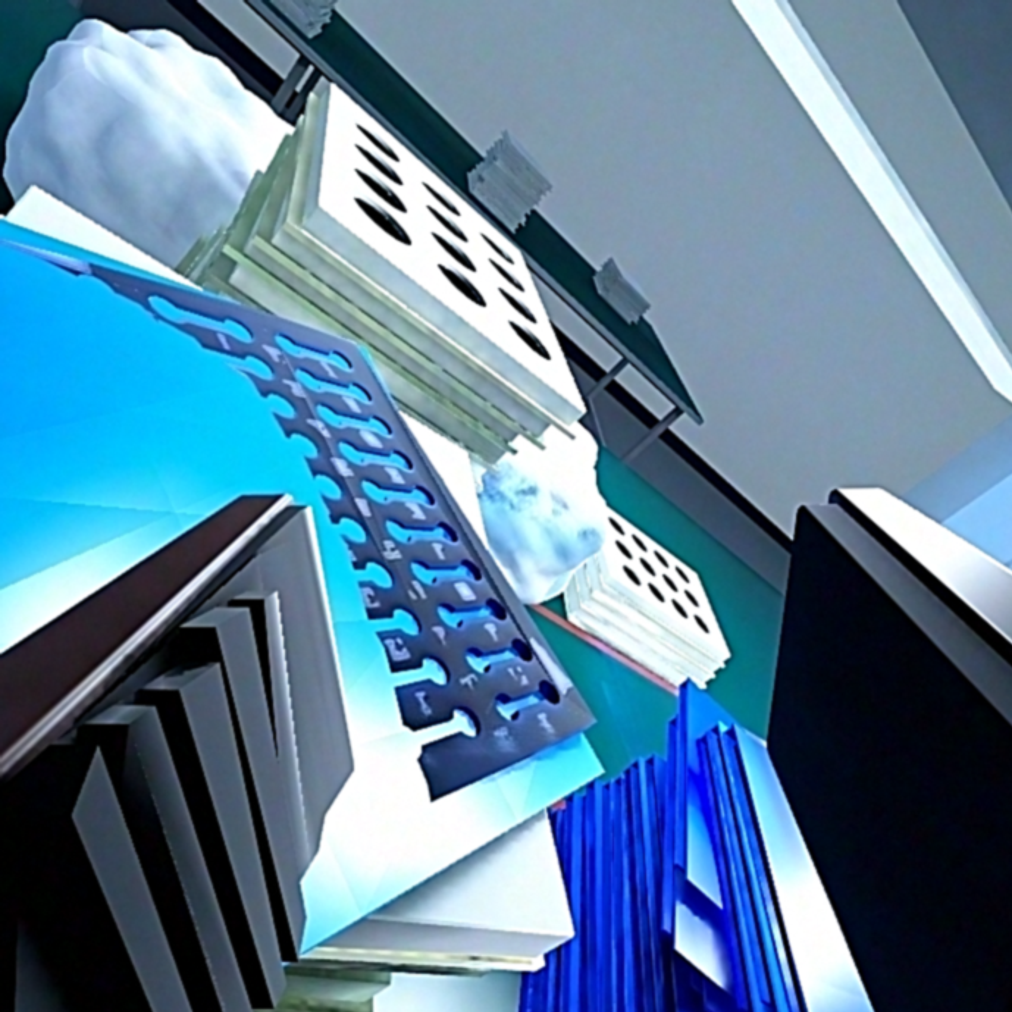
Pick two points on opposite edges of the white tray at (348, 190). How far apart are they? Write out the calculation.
Real span ≈ 27.8 cm
Edges: (297, 146), (582, 404)
Span in pixels = √((582 - 297)² + (404 - 146)²) = 384 px
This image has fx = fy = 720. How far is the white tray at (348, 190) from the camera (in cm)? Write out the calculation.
Distance from the camera = focal length · real span / span in pixels = 720 · 27.8 / 384 = 52.1 cm
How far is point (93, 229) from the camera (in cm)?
30.5
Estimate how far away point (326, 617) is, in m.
0.061
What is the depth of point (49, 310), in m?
0.237
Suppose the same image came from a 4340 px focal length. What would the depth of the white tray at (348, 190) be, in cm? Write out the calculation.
Distance from the camera = focal length · real span / span in pixels = 4340 · 27.8 / 384 = 314.2 cm
